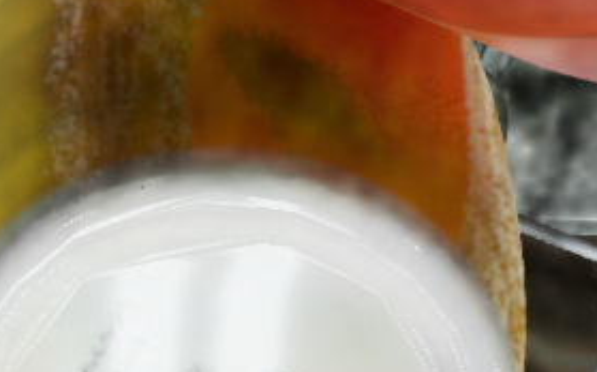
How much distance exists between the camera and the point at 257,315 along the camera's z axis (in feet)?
0.517

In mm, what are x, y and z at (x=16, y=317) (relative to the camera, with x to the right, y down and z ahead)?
(-28, 13, 153)

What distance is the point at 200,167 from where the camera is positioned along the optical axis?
14.9cm

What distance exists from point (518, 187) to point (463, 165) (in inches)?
5.80

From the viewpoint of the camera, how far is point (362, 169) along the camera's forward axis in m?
0.155

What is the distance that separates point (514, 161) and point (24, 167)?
0.172 meters

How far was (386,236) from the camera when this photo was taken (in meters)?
0.152

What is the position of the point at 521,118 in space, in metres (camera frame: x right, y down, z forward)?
(0.044, -0.013, 0.310)

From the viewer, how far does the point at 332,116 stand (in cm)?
16.0

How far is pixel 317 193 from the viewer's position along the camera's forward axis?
150 mm

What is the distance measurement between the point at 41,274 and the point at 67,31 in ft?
0.115

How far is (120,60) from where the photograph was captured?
16.5cm

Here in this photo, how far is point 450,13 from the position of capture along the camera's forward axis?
165 millimetres

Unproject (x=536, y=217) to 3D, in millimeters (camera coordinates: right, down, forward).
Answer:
(49, 6, 320)

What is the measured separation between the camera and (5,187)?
157 mm

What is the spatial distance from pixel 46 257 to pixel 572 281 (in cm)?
34.6

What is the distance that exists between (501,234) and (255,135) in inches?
1.37
